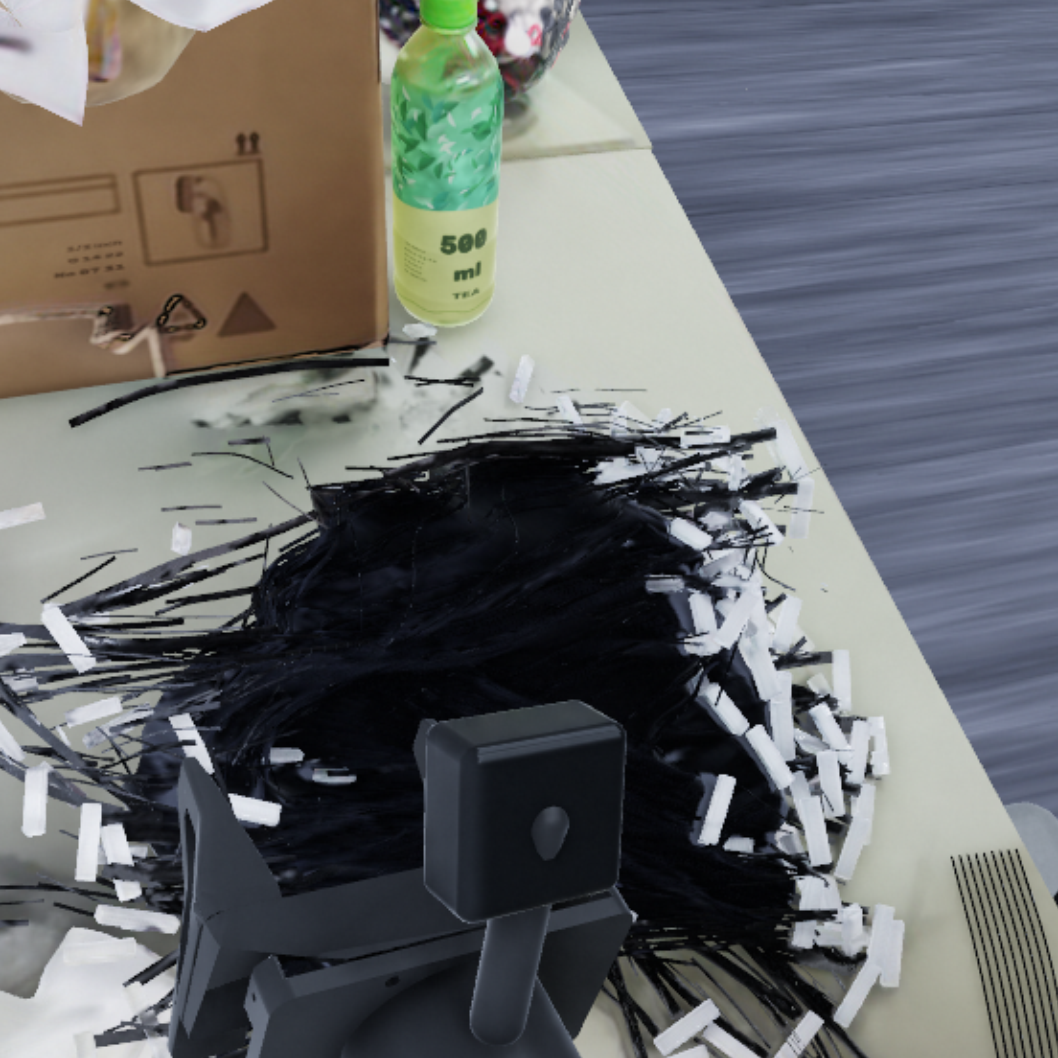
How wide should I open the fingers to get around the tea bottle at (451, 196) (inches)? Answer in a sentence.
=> The physical width of the tea bottle at (451, 196) comes out to 2.5 inches.
